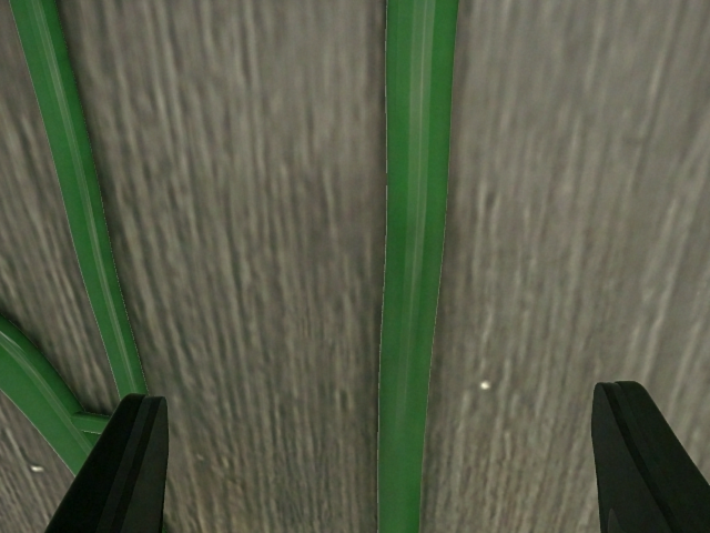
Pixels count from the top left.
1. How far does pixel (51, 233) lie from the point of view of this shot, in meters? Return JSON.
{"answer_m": 0.146}
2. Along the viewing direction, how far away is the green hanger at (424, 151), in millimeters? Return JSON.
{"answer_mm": 117}
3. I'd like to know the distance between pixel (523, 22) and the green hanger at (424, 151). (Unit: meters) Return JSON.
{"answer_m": 0.024}
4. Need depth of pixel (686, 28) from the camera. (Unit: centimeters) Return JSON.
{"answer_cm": 10.4}
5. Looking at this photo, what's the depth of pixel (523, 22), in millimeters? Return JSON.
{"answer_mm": 107}
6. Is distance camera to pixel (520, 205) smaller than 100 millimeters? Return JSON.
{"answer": false}
